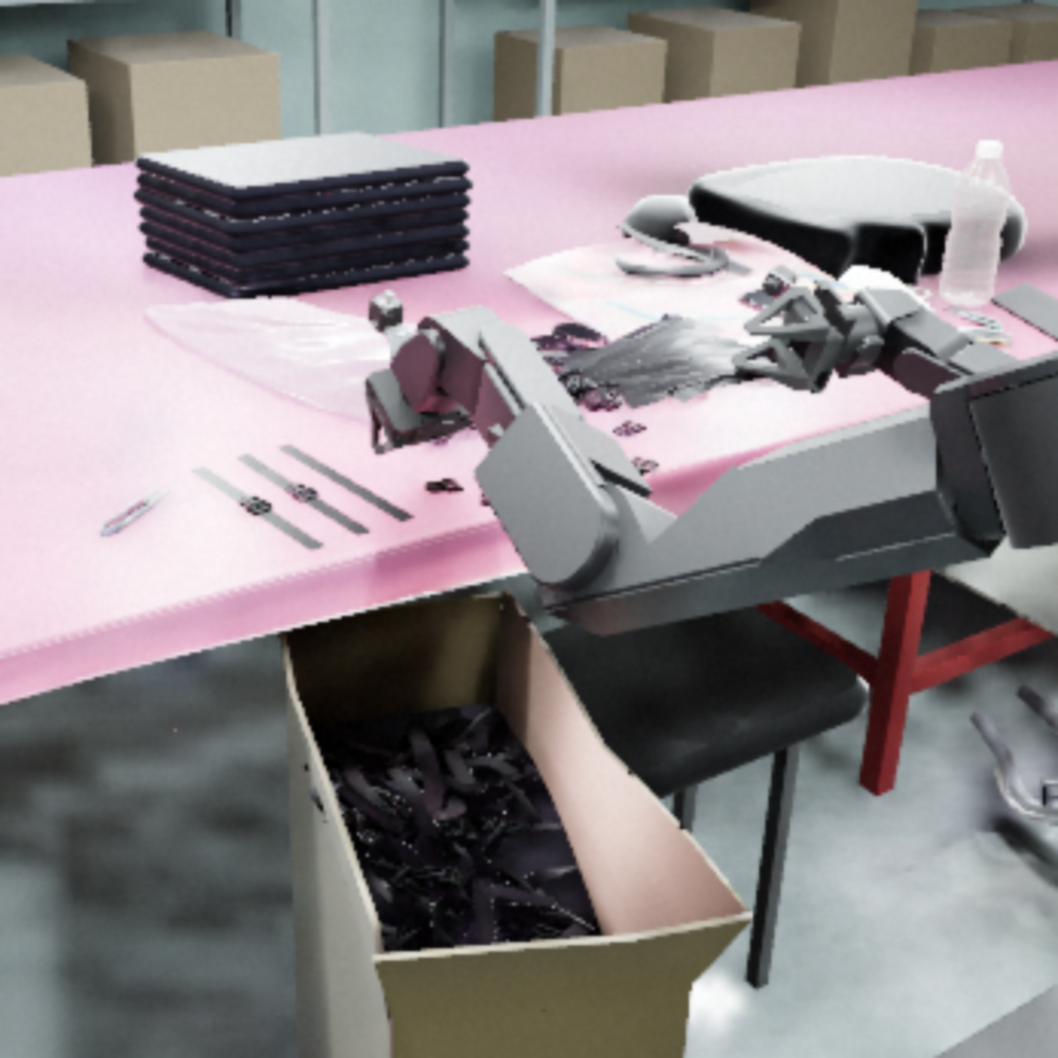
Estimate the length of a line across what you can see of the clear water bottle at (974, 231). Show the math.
True size ~ 19.1 cm
Endpoints: (963, 304), (987, 158)
Size in pixels = sqrt((987 - 963)**2 + (304 - 158)**2) = 148 px
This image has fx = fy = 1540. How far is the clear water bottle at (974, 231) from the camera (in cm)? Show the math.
Distance from the camera = focal length * true size / size in pixels = 1540 * 19.1 / 148 = 198.7 cm
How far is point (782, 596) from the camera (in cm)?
103.6
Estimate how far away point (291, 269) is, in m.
2.009
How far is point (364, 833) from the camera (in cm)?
127.6
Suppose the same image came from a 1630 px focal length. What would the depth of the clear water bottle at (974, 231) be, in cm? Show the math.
Distance from the camera = focal length * true size / size in pixels = 1630 * 19.1 / 148 = 210.4 cm
